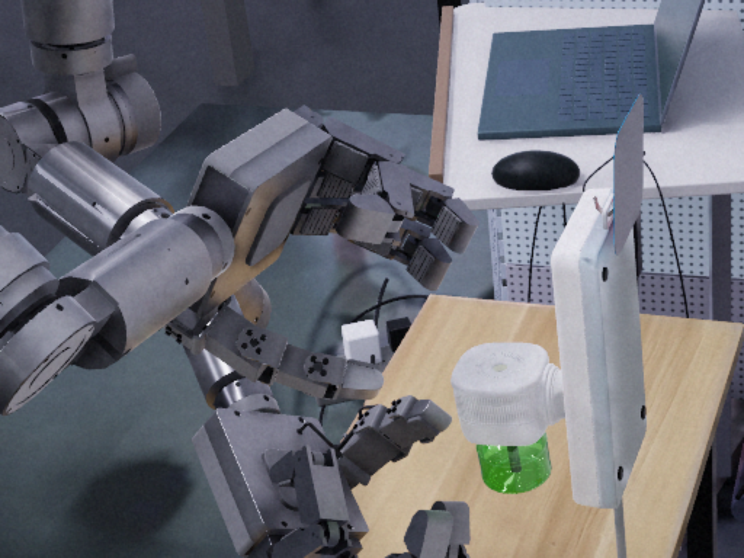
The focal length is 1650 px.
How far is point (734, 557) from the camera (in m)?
2.267
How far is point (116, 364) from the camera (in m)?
2.877
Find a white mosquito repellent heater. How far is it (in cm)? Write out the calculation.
Position in the image: (528, 369)
Edges: (507, 342), (507, 446)
Size in pixels = 446 − 342 = 104 px
Actual size ≈ 6.6 cm
Distance from the camera = focal length × actual size / size in pixels = 1650 × 6.6 / 104 = 104.7 cm
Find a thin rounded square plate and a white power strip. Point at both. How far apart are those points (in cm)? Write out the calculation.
Thin rounded square plate: pixel (628, 193), depth ≈ 93.3 cm
White power strip: pixel (593, 302), depth ≈ 93.5 cm
Gap in the image plane ≈ 6.5 cm
Depth gap = 93.5 − 93.3 = 0.2 cm
Distance = √(gap in the image plane² + depth gap²) = √(6.5² + 0.2²) = 6.5 cm
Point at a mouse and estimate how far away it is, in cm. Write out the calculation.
Position in the image: (535, 178)
Edges: (492, 170), (579, 170)
Size in pixels = 579 − 492 = 87 px
Actual size ≈ 9.6 cm
Distance from the camera = focal length × actual size / size in pixels = 1650 × 9.6 / 87 = 182.1 cm
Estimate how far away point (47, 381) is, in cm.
80.9
